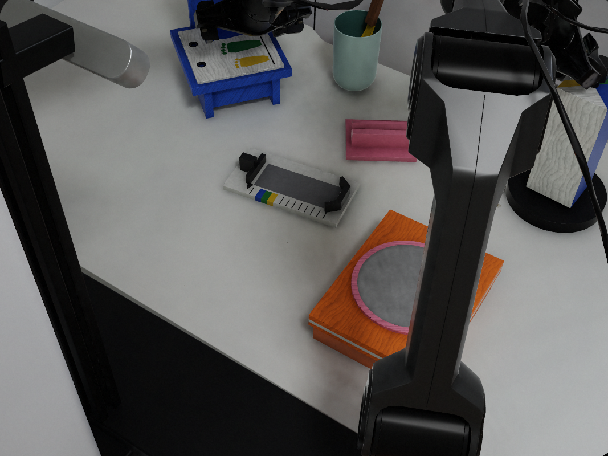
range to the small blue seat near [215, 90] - 117.3 cm
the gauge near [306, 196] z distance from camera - 109.6 cm
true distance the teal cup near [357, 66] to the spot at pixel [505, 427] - 57.7 cm
